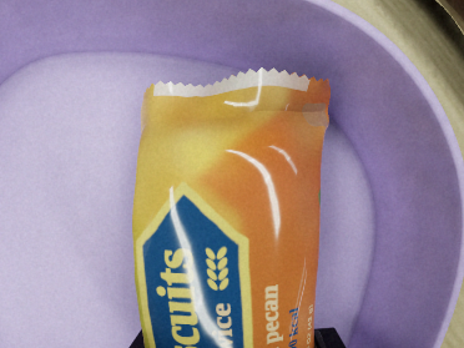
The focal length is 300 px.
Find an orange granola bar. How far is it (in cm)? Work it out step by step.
Position in the image: (205, 152)
Opposite edges: (133, 260), (317, 272)
Size in pixels = √((317 - 133)² + (272 - 260)²) = 184 px
Real size ≈ 3.8 cm
Depth = focal length × real size / size in pixels = 300 × 3.8 / 184 = 6.2 cm
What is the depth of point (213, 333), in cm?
5.5
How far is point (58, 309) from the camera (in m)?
0.084
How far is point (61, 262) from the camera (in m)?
0.082
